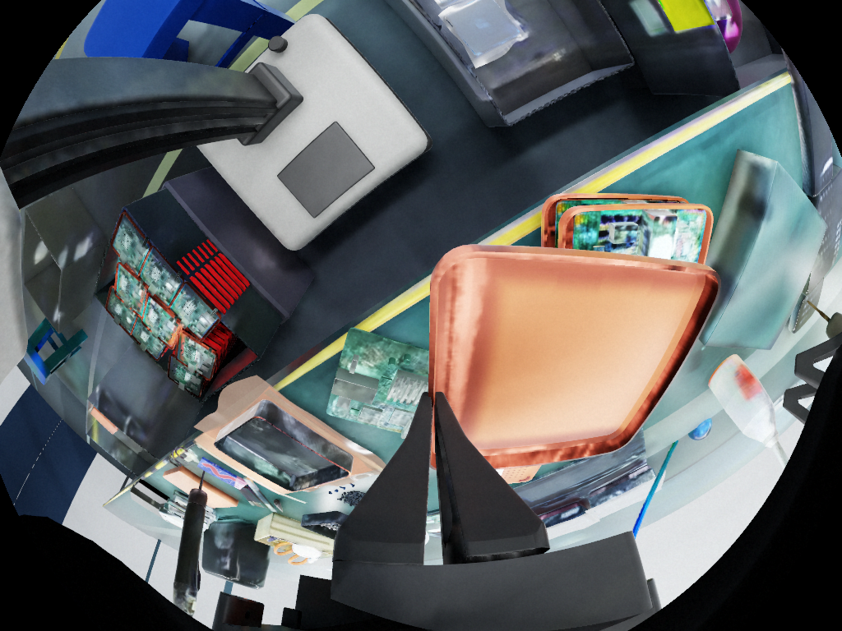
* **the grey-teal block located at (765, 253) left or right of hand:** right
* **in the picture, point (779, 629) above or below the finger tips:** below
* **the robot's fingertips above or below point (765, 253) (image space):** below
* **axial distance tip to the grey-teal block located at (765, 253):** 5.5 cm
